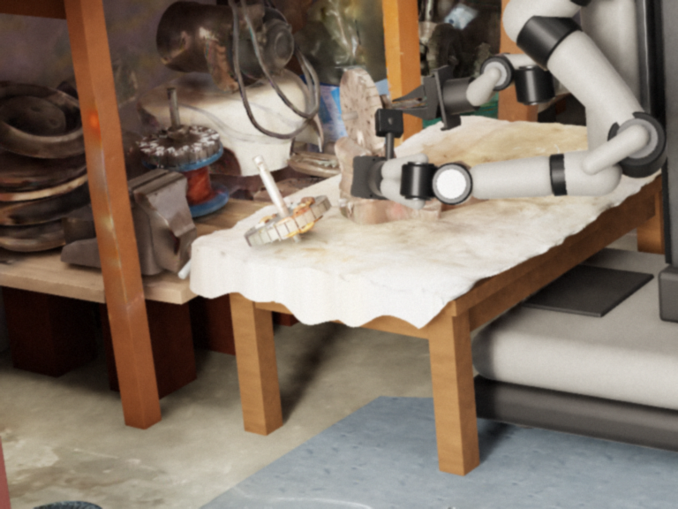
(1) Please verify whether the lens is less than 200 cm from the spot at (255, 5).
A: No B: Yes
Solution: A
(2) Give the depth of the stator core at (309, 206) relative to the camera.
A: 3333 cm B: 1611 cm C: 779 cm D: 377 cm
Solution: D
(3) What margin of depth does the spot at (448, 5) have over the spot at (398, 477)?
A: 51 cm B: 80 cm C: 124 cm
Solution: C
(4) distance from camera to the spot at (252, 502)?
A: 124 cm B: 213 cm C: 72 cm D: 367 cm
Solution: D
